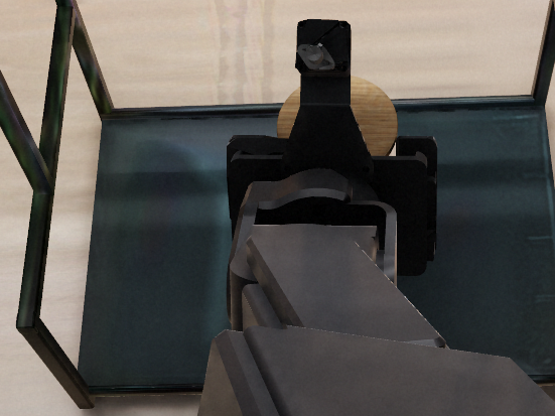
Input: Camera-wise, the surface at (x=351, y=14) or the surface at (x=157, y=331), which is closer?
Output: the surface at (x=157, y=331)
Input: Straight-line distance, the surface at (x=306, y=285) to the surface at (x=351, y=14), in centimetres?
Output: 45.8 centimetres
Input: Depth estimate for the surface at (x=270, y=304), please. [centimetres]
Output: 43.7 centimetres
